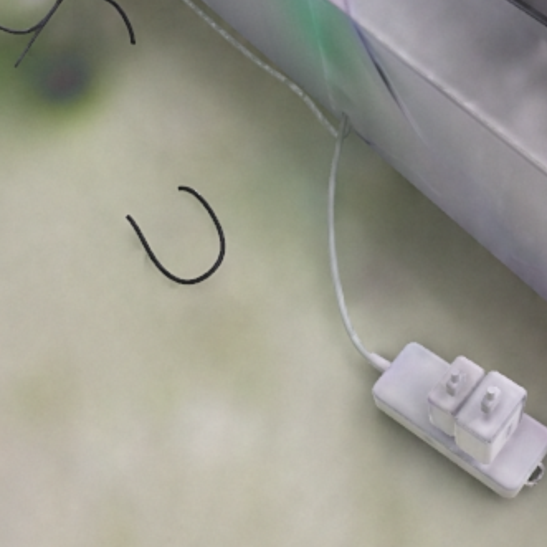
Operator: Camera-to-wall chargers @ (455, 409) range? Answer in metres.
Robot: Somewhere near 0.434 m.
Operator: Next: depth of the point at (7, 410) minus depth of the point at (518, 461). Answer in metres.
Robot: 0.140 m behind.
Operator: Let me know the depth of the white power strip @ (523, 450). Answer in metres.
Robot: Depth: 0.460 m.
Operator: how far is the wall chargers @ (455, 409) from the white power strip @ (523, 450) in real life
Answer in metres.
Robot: Straight line: 0.066 m.
